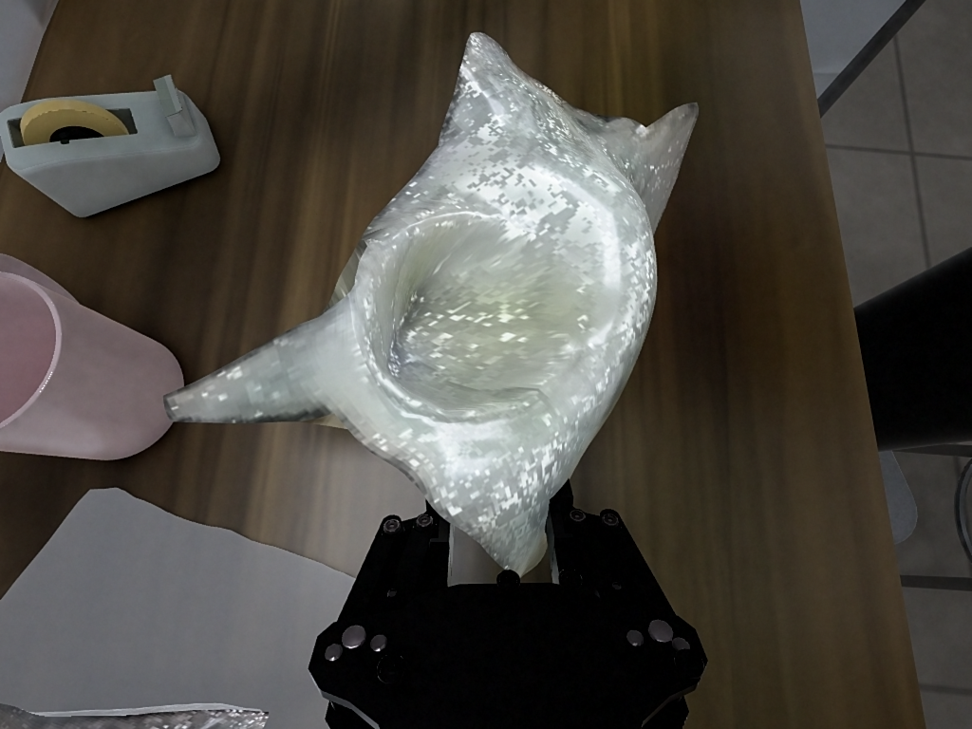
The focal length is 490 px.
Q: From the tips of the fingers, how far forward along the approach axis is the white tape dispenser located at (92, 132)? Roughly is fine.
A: 21 cm more.
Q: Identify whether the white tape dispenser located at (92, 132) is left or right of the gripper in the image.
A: The answer is left.
